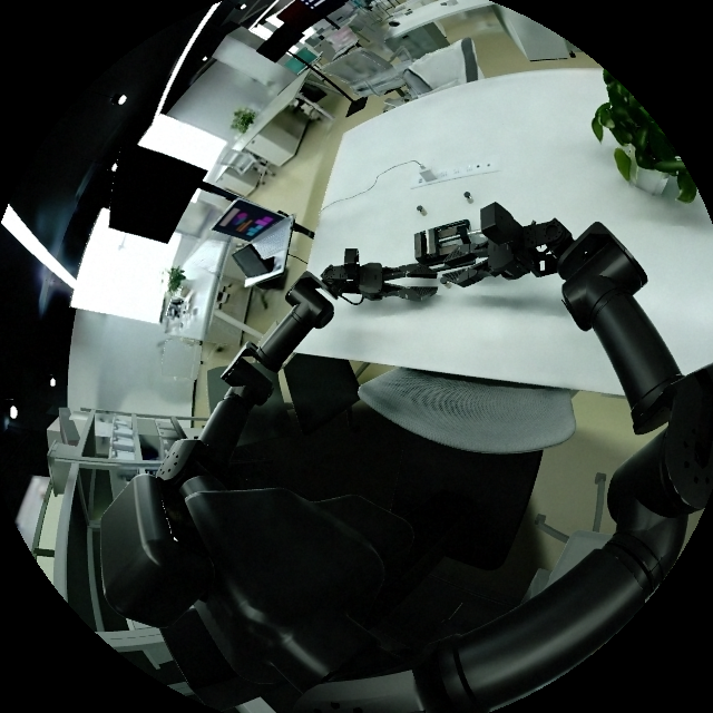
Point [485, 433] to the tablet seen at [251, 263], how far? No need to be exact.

104 cm

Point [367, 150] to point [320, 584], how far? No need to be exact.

132 cm

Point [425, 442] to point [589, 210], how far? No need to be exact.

98 cm

